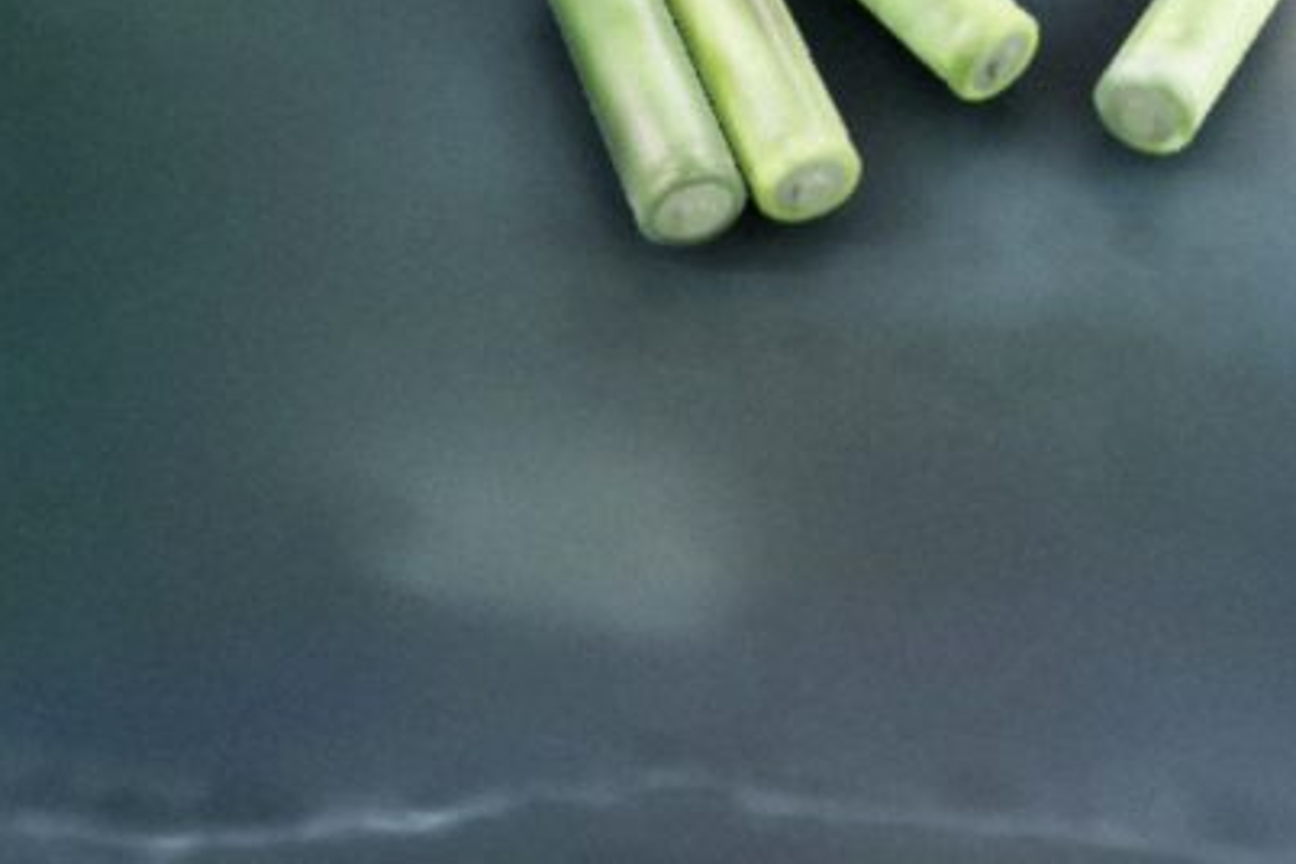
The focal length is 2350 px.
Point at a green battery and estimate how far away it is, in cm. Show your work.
Pixel: (646, 66)
Opposite edges: (590, 98), (689, 58)
Span in pixels = √((689 - 590)² + (98 - 58)²) = 107 px
Real span ≈ 1.4 cm
Distance from the camera = focal length · real span / span in pixels = 2350 · 1.4 / 107 = 30.7 cm
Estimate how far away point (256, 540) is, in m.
0.267
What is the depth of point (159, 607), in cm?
26.1
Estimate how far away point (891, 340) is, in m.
0.292
